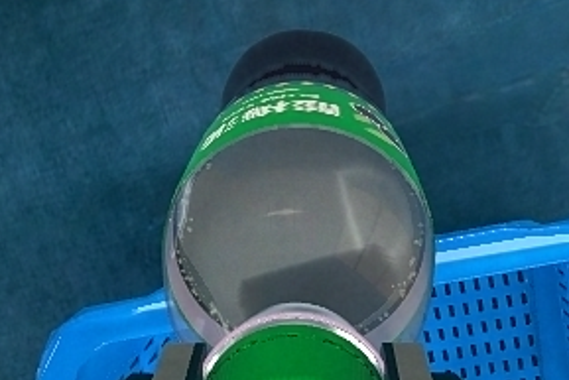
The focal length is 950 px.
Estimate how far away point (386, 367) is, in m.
0.15
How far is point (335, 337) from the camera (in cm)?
15.0
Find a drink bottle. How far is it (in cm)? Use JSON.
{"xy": [288, 235], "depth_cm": 17.8}
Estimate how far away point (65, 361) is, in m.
0.39
